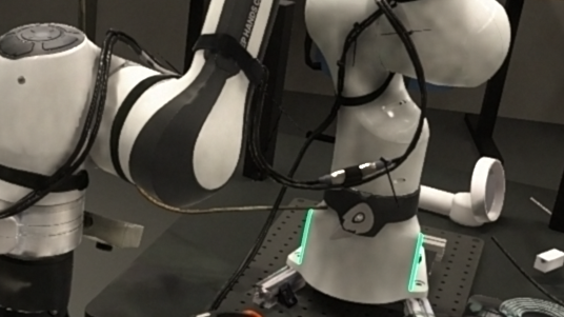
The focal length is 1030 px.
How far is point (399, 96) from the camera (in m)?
1.25
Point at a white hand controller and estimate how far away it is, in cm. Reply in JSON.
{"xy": [452, 205], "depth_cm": 167.2}
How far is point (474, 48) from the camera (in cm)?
111.2
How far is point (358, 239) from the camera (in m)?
1.27
